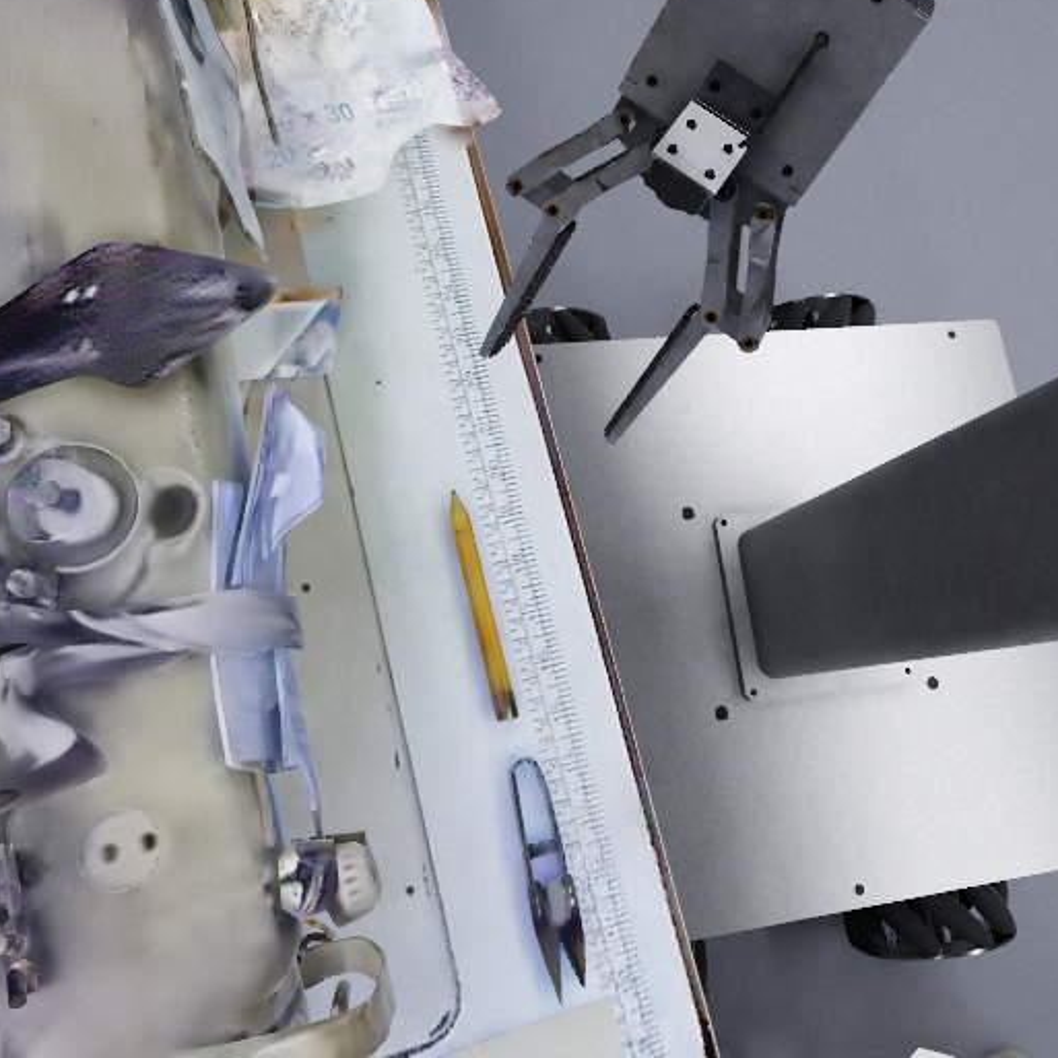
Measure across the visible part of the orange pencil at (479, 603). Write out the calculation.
Physical size ~ 11.6 cm
Opposite edges: (451, 494), (509, 721)
Apparent size = sqrt((509 - 451)**2 + (721 - 494)**2) = 234 px
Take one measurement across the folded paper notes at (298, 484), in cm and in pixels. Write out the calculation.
Physical size ~ 2.3 cm
Opposite edges: (251, 476), (325, 489)
Apparent size = sqrt((325 - 251)**2 + (489 - 476)**2) = 75 px
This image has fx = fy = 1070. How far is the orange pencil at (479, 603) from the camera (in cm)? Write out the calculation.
Depth = focal length * physical size / apparent size = 1070 * 11.6 / 234 = 53.0 cm
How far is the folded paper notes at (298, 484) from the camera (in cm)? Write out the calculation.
Depth = focal length * physical size / apparent size = 1070 * 2.3 / 75 = 32.8 cm
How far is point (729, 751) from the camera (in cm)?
98.1
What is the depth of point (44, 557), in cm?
28.7
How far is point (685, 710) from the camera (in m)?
0.984
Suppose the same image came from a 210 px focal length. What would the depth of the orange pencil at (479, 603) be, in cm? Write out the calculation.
Depth = focal length * physical size / apparent size = 210 * 11.6 / 234 = 10.4 cm
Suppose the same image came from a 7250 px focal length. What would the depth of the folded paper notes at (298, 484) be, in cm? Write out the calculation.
Depth = focal length * physical size / apparent size = 7250 * 2.3 / 75 = 222.3 cm
